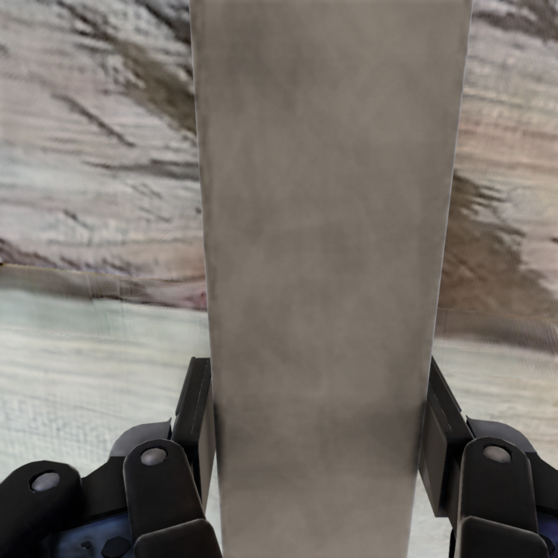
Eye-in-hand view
greater camera distance (the point at (x=68, y=0), the point at (x=314, y=231)): point at (x=68, y=0)
the point at (x=331, y=176) range from camera (cm): 10
the point at (x=537, y=506) compared to the point at (x=127, y=286), nearer: point at (x=537, y=506)
the point at (x=479, y=275) depth estimate (cm): 18
viewer distance to the point at (x=538, y=78) (cm): 16
